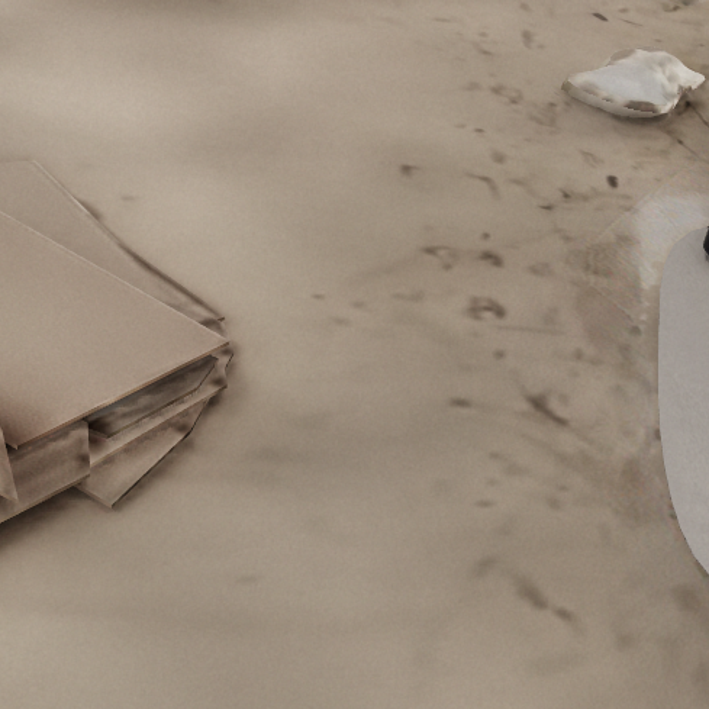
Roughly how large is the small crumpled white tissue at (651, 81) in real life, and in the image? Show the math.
Physical span ≈ 8.7 cm
Opposite edges: (564, 81), (702, 81)
Span in the image = 702 - 564 = 138 px
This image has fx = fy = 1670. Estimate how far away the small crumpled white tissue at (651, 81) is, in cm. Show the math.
Distance = focal length * physical span / span in the image = 1670 * 8.7 / 138 = 105.3 cm
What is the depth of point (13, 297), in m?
0.81
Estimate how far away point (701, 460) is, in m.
0.77
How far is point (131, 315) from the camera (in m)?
0.81
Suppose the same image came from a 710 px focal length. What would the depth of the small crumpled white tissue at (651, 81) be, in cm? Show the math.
Distance = focal length * physical span / span in the image = 710 * 8.7 / 138 = 44.8 cm
